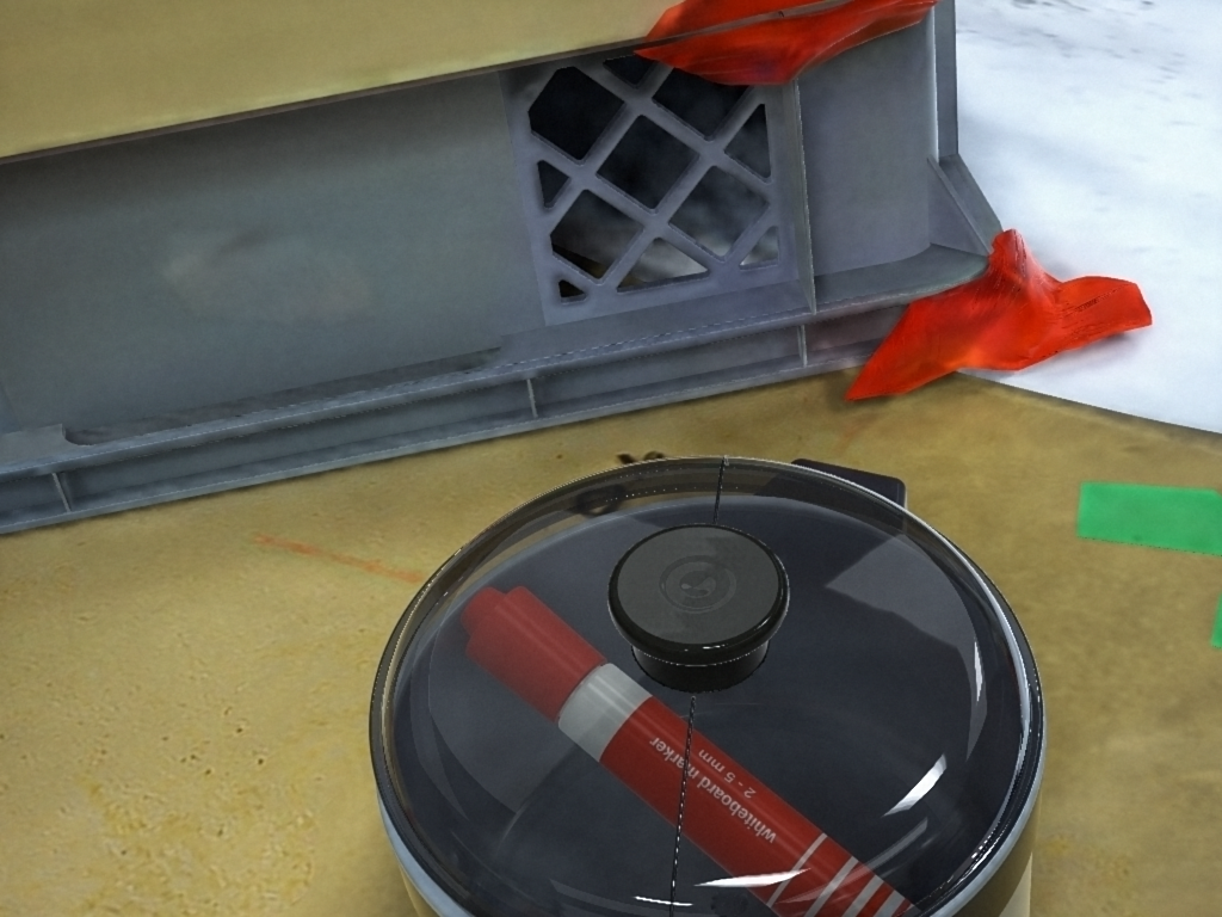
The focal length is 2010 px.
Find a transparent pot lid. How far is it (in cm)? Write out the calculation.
Position in the image: (652, 759)
Edges: (372, 685), (1041, 685)
Size in pixels = 1041 − 372 = 669 px
True size ≈ 12.1 cm
Depth = focal length × true size ÷ size in pixels = 2010 × 12.1 ÷ 669 = 36.4 cm
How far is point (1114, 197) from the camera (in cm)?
59.4
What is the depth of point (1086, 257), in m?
0.573
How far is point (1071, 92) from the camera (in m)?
0.643
